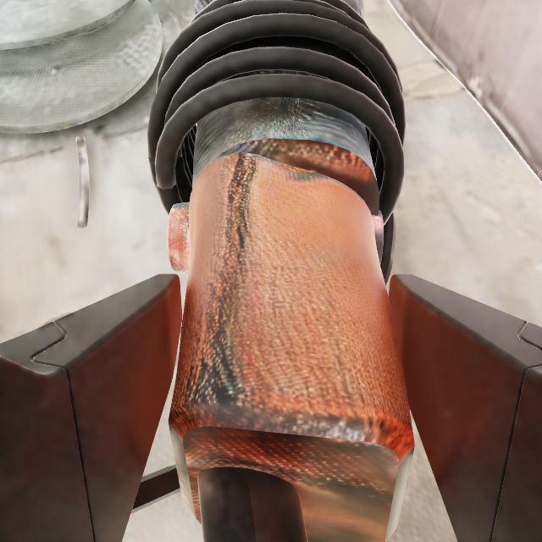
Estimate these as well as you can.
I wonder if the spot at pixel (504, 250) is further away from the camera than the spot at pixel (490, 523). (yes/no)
yes
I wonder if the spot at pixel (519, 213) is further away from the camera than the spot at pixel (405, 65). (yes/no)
no
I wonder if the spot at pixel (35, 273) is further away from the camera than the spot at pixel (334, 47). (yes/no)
yes
